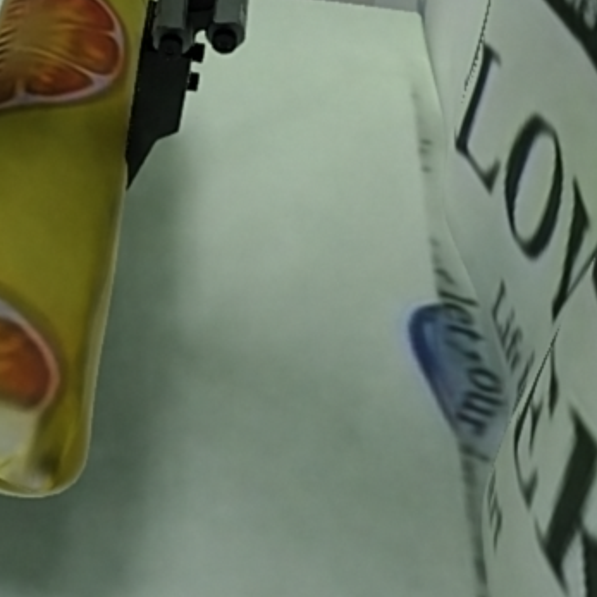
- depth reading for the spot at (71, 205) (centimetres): 33.6
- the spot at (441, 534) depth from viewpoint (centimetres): 38.2
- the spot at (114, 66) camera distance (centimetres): 38.8
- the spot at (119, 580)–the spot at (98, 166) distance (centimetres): 10.6
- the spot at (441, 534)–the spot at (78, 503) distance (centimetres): 10.0
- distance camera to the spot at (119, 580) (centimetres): 34.9
